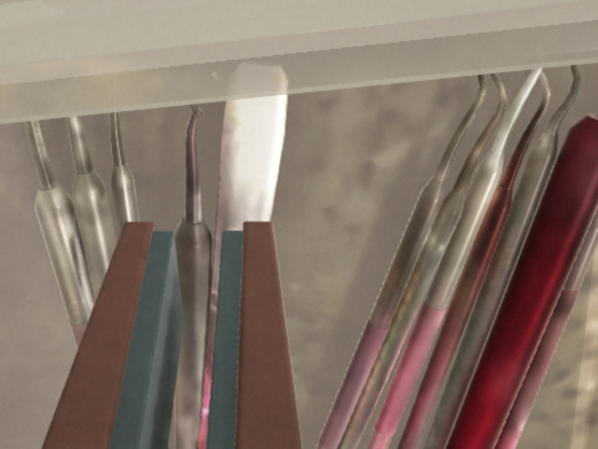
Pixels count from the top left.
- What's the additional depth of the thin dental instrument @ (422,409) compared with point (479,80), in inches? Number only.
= 1.2
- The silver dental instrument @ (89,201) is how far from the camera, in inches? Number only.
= 4.8
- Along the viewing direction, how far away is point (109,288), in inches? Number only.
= 3.3
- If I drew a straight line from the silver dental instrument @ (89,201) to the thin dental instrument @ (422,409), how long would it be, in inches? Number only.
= 3.3
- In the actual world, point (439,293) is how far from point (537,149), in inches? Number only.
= 1.3
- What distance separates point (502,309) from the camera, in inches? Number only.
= 5.2
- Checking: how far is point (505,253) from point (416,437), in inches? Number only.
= 1.9
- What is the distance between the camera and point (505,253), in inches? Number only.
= 5.0
